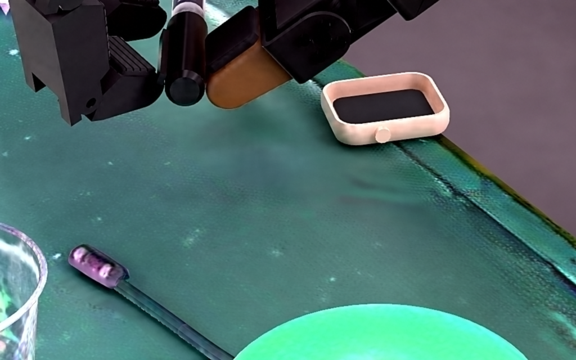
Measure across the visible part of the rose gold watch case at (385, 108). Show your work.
Actual size ≈ 4.6 cm
Opposite edges: (325, 116), (445, 101)
Size in pixels = √((445 − 325)² + (116 − 101)²) = 121 px
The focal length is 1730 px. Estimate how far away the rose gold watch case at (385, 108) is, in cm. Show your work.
Depth = focal length × actual size / size in pixels = 1730 × 4.6 / 121 = 65.8 cm
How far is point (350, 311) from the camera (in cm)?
42.5
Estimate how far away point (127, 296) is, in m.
0.566
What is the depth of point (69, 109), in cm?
56.3
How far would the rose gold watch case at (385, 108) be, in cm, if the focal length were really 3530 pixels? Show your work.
Depth = focal length × actual size / size in pixels = 3530 × 4.6 / 121 = 134.2 cm
